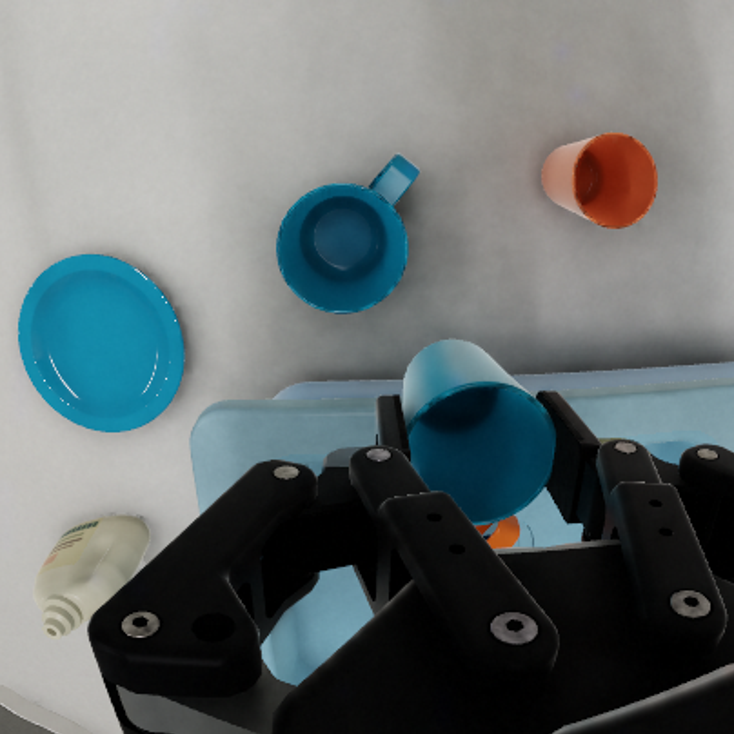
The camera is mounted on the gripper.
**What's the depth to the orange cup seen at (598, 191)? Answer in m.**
About 0.280 meters

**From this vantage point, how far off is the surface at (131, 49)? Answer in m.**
About 0.256 meters

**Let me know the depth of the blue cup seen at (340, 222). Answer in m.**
About 0.285 meters

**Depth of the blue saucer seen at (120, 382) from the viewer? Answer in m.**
About 0.309 meters

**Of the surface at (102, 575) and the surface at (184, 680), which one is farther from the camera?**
The surface at (102, 575)

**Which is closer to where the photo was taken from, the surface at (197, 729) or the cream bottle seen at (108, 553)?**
The surface at (197, 729)

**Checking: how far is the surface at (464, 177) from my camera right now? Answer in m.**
About 0.283 meters

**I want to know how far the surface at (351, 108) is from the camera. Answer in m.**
About 0.271 meters

